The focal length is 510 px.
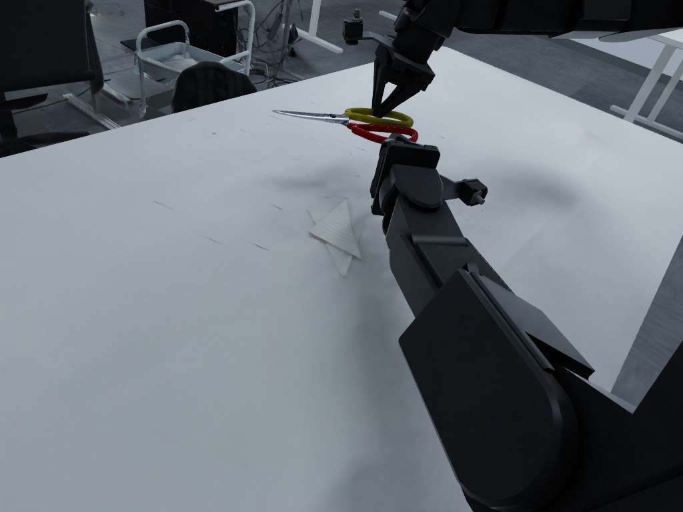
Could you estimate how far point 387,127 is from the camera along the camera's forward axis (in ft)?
2.443

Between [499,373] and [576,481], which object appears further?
[499,373]

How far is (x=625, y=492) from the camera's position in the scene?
0.238 meters

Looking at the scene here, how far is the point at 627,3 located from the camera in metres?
0.703

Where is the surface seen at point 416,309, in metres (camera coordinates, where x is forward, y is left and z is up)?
(0.464, -0.068, -0.049)

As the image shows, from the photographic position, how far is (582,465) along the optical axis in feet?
0.846

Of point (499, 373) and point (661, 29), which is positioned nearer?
point (499, 373)

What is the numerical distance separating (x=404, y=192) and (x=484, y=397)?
296 mm

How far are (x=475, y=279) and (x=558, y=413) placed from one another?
0.418ft

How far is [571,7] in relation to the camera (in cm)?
70.5

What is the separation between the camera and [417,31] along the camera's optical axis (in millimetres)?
690

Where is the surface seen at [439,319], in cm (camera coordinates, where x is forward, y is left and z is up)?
(37.2, -7.2, -4.6)

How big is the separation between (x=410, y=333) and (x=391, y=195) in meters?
0.233

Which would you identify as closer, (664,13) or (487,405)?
(487,405)

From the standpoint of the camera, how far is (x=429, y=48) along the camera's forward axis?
0.707 m

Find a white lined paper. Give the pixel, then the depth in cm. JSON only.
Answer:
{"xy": [339, 259], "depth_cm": 67.8}

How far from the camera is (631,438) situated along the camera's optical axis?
24.4 centimetres

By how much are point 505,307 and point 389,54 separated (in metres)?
0.511

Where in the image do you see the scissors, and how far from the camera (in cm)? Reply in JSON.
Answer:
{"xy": [360, 128], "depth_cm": 73.5}
